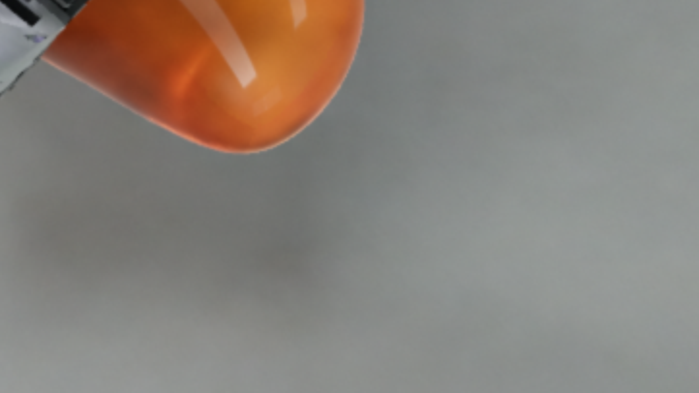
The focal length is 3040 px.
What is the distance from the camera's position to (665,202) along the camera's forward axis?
667 mm

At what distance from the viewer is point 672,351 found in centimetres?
63.7

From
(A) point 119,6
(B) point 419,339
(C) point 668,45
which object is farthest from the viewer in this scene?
(C) point 668,45

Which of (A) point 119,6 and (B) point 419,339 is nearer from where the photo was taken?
(A) point 119,6

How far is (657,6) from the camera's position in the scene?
71.0 centimetres

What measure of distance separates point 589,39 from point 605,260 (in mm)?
69

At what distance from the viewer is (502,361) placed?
0.64 metres

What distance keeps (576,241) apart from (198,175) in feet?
0.28

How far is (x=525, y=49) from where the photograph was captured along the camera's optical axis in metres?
0.70

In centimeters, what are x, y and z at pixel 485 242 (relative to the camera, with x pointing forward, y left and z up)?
(65.8, -2.9, -1.0)

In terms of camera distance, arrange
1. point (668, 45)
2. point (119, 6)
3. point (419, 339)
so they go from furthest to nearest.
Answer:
1. point (668, 45)
2. point (419, 339)
3. point (119, 6)

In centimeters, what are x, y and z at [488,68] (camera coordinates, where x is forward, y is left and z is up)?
(69.6, -3.2, 2.9)

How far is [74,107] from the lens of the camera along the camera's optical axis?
2.255 ft

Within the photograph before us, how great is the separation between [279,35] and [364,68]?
14.1 centimetres

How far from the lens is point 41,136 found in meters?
0.68

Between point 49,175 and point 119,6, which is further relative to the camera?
point 49,175

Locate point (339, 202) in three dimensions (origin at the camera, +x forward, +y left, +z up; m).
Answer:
(0.667, 0.002, -0.001)

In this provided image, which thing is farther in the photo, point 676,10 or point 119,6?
point 676,10

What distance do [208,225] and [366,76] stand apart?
0.06 m

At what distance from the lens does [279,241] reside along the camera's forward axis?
659mm

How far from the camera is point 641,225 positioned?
2.171 ft

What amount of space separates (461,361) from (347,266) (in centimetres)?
3.6
